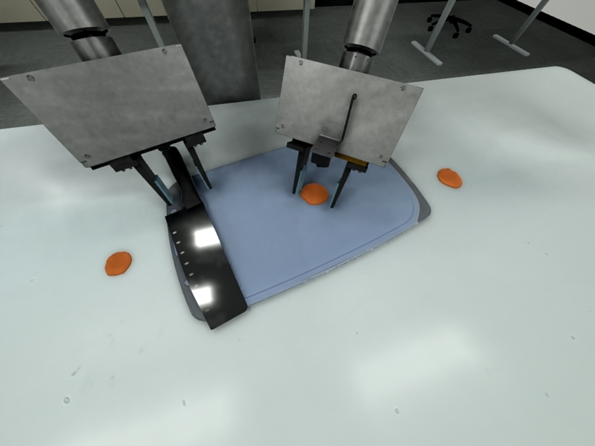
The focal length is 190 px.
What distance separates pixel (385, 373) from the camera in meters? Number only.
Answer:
0.216
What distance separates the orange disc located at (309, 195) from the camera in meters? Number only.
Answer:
0.314
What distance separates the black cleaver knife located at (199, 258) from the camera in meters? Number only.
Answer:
0.258
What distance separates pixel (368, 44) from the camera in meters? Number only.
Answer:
0.192
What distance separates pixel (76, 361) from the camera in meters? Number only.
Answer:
0.210
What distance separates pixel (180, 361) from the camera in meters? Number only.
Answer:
0.214
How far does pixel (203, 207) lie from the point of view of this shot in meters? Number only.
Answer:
0.292
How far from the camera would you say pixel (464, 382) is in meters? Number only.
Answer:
0.215
